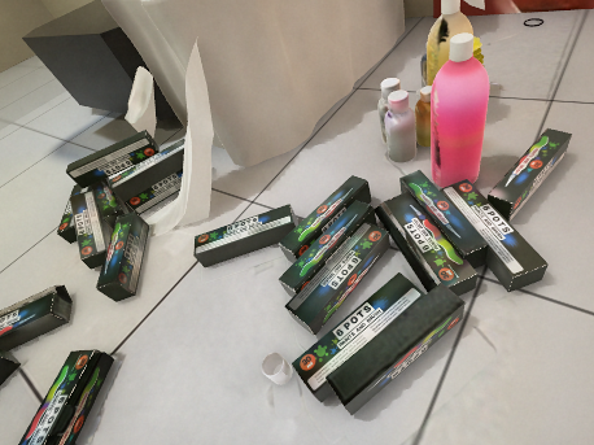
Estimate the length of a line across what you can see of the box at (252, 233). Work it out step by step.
Real span ≈ 16.6 cm
Opposite edges: (193, 254), (296, 219)
Span in pixels = √((296 − 193)² + (254 − 219)²) = 109 px
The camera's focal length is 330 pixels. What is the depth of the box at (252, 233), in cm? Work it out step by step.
Distance = focal length × real span ÷ span in pixels = 330 × 16.6 ÷ 109 = 50.3 cm
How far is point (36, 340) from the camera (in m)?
0.505
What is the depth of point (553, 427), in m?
0.291
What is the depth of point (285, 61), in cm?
58.0
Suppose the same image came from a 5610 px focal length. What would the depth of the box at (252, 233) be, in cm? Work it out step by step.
Distance = focal length × real span ÷ span in pixels = 5610 × 16.6 ÷ 109 = 854.4 cm
